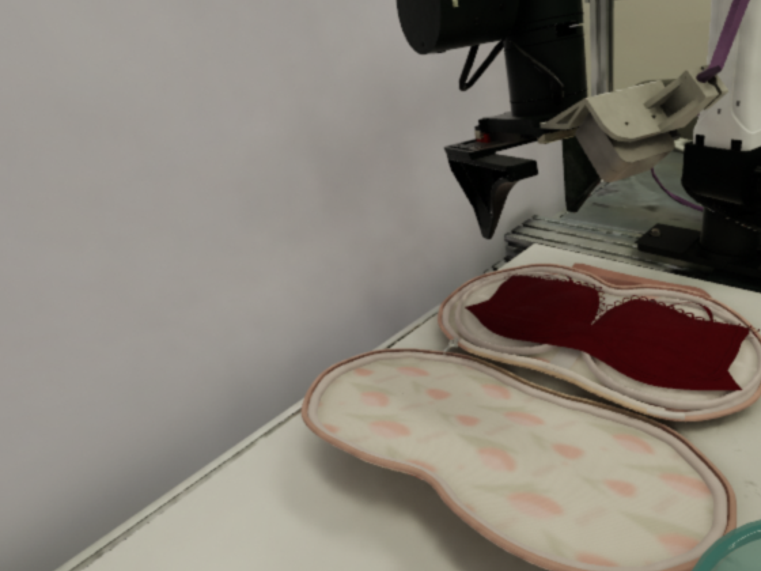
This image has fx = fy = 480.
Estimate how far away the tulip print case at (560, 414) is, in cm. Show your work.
True size ≈ 31.2 cm
Edge pixels: (337, 362), (697, 447)
Size in pixels = √((697 - 337)² + (447 - 362)²) = 370 px
Distance from the camera = focal length × true size / size in pixels = 480 × 31.2 / 370 = 40.5 cm
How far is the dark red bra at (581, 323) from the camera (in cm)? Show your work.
True size ≈ 25.4 cm
Edge pixels: (481, 302), (735, 357)
Size in pixels = √((735 - 481)² + (357 - 302)²) = 260 px
Distance from the camera = focal length × true size / size in pixels = 480 × 25.4 / 260 = 46.9 cm
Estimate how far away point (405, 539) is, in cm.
33.8
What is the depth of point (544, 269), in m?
0.621
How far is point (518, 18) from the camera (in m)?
0.323
